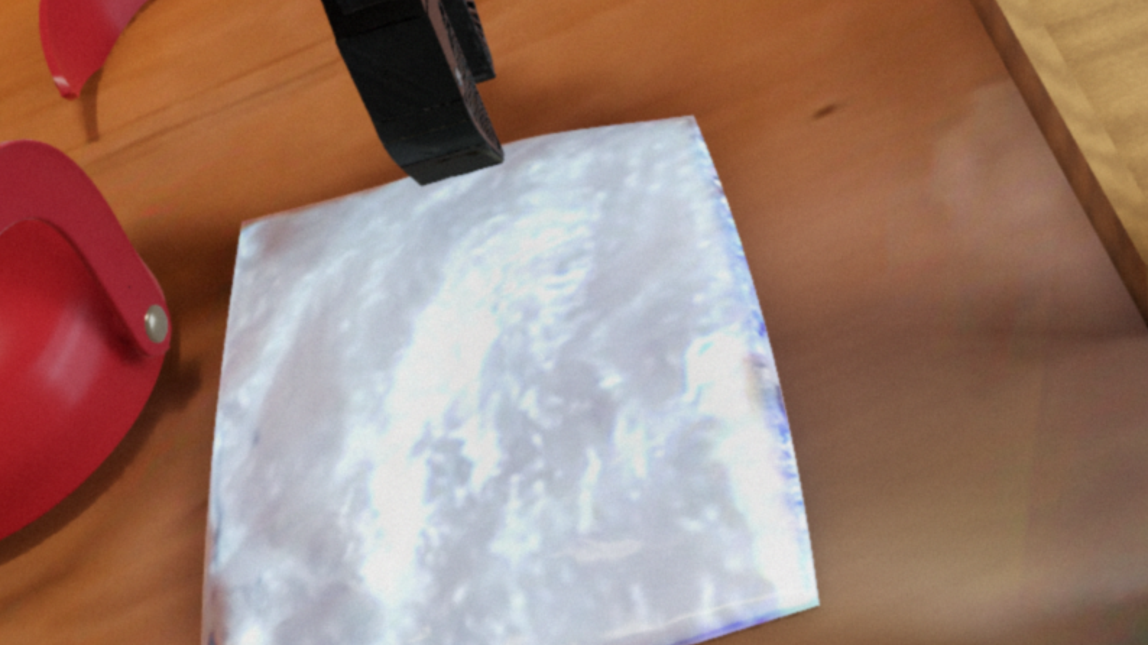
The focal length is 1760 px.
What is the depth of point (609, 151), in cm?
52.2
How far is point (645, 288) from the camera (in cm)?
47.7
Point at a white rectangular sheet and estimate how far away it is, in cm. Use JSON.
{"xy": [580, 327], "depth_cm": 47.3}
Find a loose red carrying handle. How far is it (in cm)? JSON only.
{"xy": [91, 3], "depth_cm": 65.8}
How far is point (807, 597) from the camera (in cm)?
40.4
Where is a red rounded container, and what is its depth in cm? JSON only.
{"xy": [31, 339], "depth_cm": 48.2}
